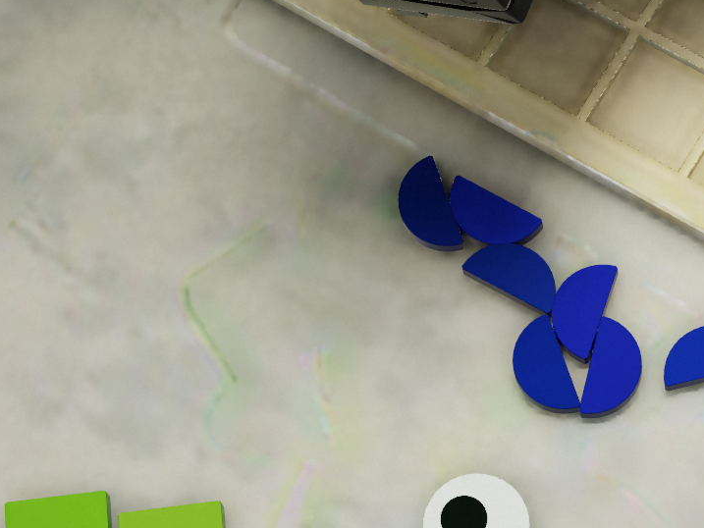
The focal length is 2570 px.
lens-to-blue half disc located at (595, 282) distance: 0.62 meters.
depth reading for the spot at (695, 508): 0.60 meters.
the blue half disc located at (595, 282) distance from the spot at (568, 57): 0.06 meters.
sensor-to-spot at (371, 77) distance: 0.65 meters.
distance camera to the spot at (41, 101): 0.66 meters.
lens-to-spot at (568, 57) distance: 0.64 meters.
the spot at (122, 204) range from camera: 0.65 meters.
